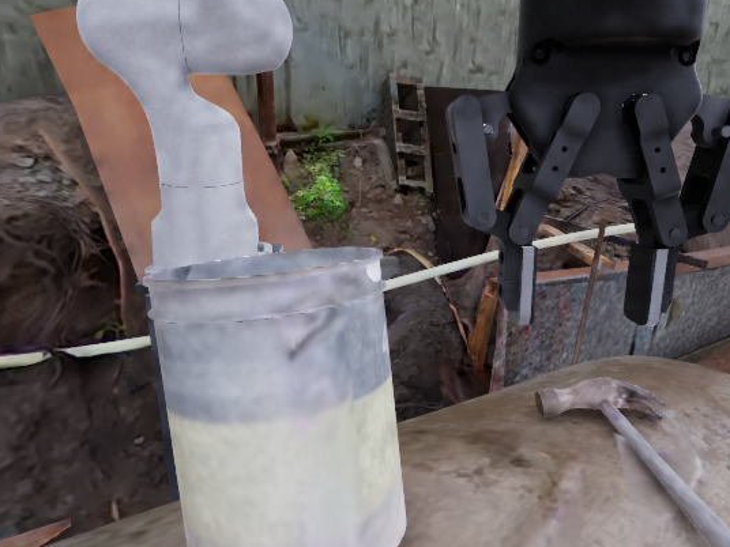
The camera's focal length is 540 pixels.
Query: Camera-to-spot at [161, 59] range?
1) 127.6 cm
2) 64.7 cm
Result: 2
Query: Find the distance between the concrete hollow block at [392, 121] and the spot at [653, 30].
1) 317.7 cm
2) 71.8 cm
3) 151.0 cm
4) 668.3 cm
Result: 3
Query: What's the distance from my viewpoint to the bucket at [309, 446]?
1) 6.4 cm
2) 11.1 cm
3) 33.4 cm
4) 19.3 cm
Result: 3
